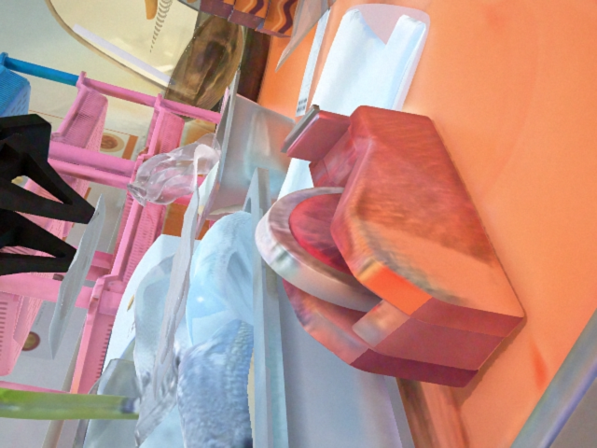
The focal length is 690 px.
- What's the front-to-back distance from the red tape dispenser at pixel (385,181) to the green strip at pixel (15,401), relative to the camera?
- 10.7 cm.
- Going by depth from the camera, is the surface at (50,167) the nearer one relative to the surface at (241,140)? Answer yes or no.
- Yes.
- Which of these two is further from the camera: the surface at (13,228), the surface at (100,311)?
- The surface at (100,311).
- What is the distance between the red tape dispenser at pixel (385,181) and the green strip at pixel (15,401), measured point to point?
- 28.0 cm.
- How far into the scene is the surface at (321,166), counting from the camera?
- 41.5 cm.
